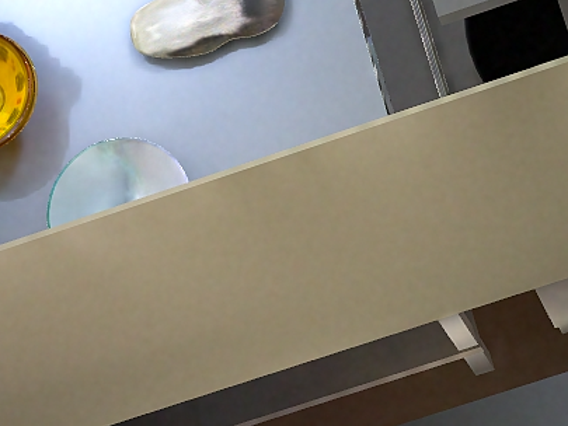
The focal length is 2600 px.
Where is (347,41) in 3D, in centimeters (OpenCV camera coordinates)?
(10.2, -27.8, 421.4)

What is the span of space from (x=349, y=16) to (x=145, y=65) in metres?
0.349

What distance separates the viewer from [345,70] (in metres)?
4.200

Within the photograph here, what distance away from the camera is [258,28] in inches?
166.43

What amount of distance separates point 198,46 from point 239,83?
89 mm

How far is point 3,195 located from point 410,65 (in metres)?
0.702

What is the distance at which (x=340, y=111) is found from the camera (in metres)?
4.182

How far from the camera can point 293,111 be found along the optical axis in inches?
165.36

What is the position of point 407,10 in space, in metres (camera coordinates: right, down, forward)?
(0.200, -0.328, 4.214)

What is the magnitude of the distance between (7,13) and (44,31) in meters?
0.075

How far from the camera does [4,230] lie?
167.49 inches

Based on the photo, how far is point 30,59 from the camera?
424.7 centimetres

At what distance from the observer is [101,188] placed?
4207 mm

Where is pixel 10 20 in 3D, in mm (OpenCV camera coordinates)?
(-458, -323, 4359)

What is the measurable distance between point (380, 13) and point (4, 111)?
0.637 meters

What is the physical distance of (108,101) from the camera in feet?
14.034

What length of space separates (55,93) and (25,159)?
0.397 feet

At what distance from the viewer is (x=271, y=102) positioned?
4.213 m
